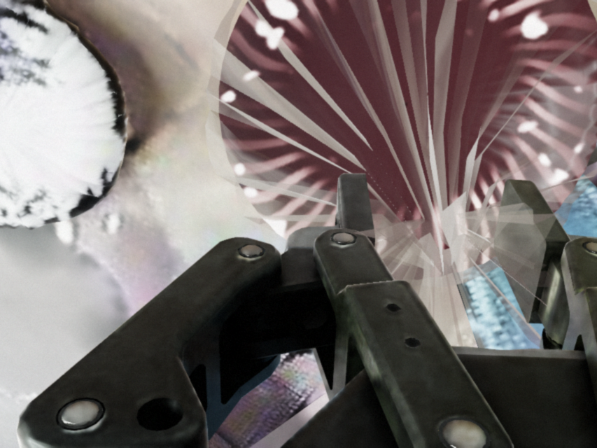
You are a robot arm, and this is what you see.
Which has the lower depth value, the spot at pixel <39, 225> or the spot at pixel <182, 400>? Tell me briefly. The spot at pixel <182, 400>.
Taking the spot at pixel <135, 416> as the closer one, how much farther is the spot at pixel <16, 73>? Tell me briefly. 13.1 inches more distance.
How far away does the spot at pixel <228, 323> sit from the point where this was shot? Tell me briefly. About 4.8 inches from the camera.
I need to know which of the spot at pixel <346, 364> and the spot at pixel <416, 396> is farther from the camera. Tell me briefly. The spot at pixel <346, 364> sits farther back.
